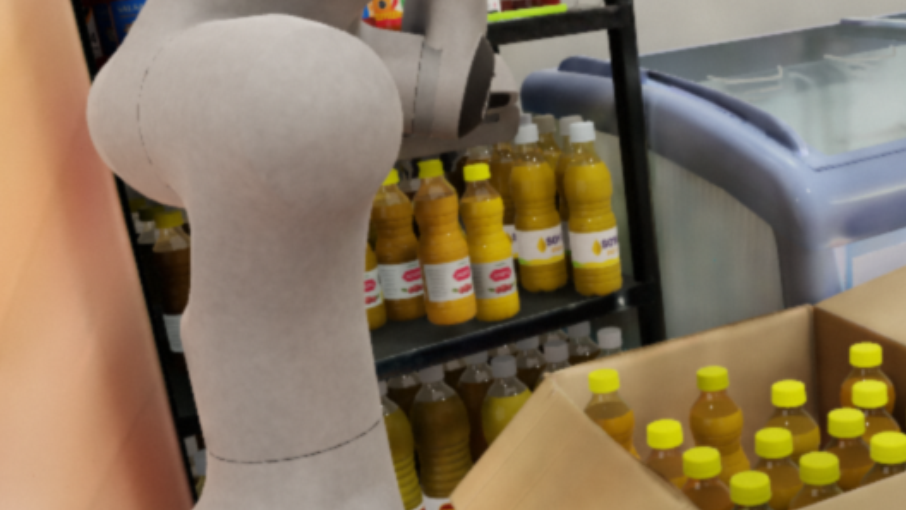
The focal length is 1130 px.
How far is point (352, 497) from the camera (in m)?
0.68
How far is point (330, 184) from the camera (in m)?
0.57
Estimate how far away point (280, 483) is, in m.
0.66
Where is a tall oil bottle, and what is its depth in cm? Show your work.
Pixel: (587, 205)
Edges: (583, 142), (599, 294)
Size in pixels = √((599 - 583)² + (294 - 142)²) = 153 px
Real size ≈ 19.9 cm
Depth = focal length × real size / size in pixels = 1130 × 19.9 / 153 = 147.0 cm
